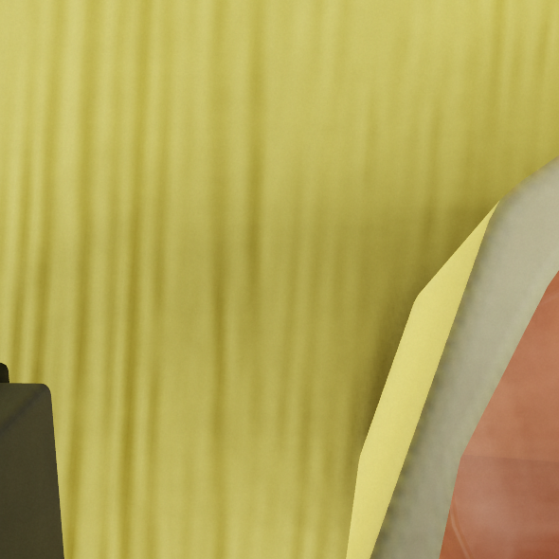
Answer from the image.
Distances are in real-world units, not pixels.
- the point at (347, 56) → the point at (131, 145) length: 35mm
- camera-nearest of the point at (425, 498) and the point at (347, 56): the point at (425, 498)
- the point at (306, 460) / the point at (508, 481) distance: 30mm
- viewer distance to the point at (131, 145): 155mm
